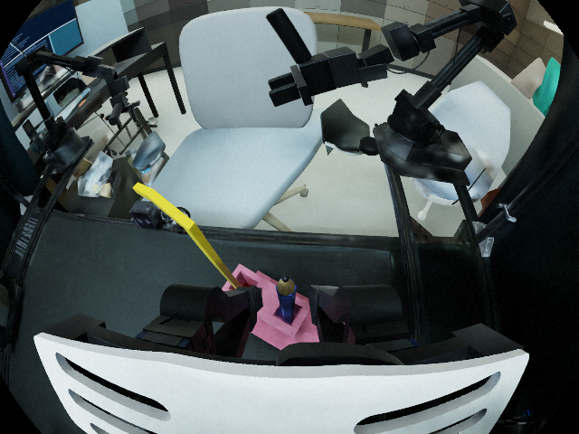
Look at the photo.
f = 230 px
**Question:** gap between jaw tips and the surface at <114, 281>, in millimetres? Answer in JSON.
**Answer:** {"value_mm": 338}

**Question:** How far away along the pointing direction is the surface at <457, 234> from the gripper fingertips, in millimetres? Answer in JSON.
**Answer:** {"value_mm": 193}

**Question:** Still short of the surface at <166, 285> after the jaws advance 300 millimetres straight ahead? Answer in JSON.
**Answer:** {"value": false}

**Question:** how about the surface at <457, 234>, up or down from the gripper's centerline in the gripper cam? Answer in JSON.
**Answer:** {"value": "up"}

**Question:** For the surface at <457, 234>, what's the left/right correction for the gripper, in millimetres? Answer in JSON. Positive means right.
**Answer:** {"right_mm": 314}

**Question:** How far left or right of the fingertips is the surface at <166, 285>, in millimetres? Answer in JSON. Count right as positive.
**Answer:** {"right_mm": -184}

